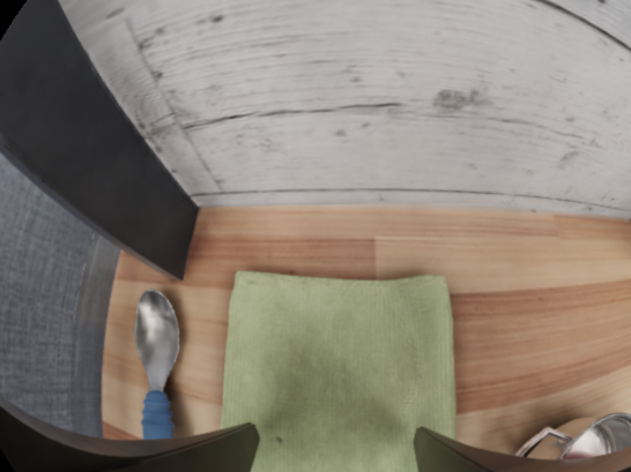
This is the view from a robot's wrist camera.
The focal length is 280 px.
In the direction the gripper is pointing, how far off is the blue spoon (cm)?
4
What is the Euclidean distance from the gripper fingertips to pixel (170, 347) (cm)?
9
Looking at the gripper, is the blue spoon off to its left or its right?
left
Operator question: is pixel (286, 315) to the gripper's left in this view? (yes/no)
Yes
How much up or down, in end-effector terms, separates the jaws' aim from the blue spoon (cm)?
up 2
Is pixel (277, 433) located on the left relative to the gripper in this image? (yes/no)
Yes
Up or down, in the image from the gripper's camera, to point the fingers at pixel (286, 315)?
up
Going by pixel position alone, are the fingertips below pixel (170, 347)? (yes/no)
Yes
